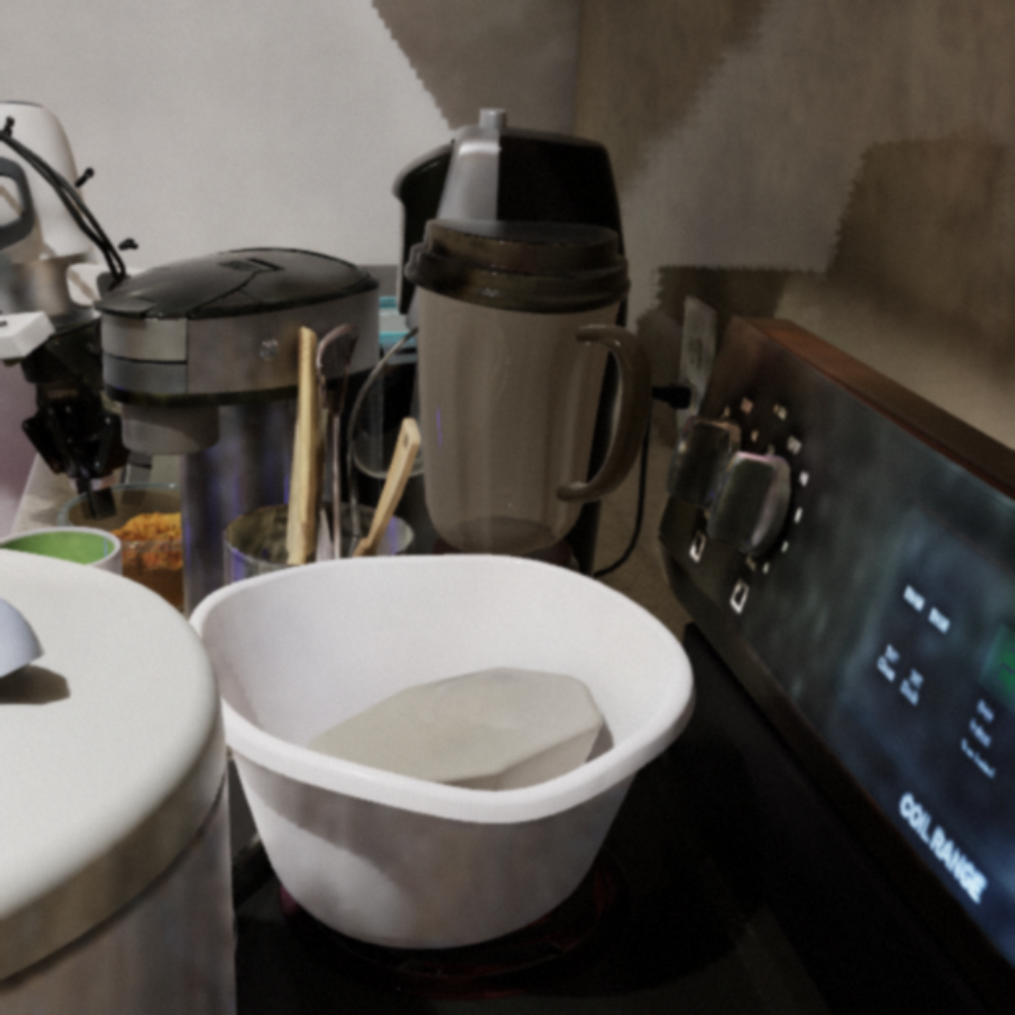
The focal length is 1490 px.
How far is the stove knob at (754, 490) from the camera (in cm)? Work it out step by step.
Real size ≈ 5.0 cm
Opposite edges: (736, 547), (767, 454)
Size in pixels = √((767 − 736)² + (547 − 454)²) = 98 px
Depth = focal length × real size ÷ size in pixels = 1490 × 5.0 ÷ 98 = 76.0 cm
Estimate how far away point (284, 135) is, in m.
1.642
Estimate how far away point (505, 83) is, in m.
1.668
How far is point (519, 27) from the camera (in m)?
1.651
